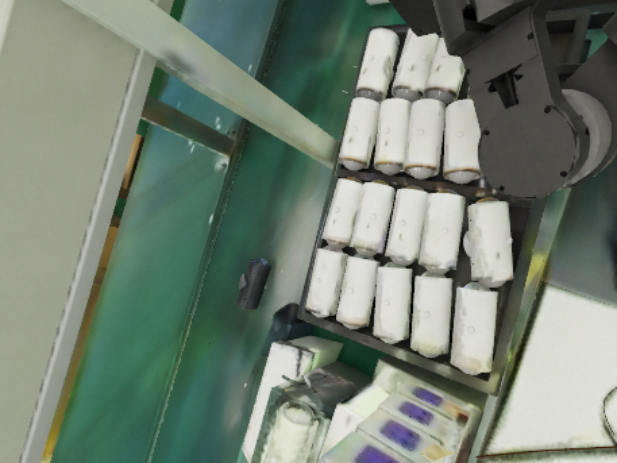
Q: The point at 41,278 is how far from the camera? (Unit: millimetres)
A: approximately 338 millimetres
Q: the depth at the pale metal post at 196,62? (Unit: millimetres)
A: approximately 378 millimetres
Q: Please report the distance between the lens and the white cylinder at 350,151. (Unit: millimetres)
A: approximately 547 millimetres
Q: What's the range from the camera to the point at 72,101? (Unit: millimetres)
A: approximately 321 millimetres
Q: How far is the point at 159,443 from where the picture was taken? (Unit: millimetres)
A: approximately 913 millimetres
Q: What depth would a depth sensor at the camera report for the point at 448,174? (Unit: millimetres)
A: approximately 469 millimetres
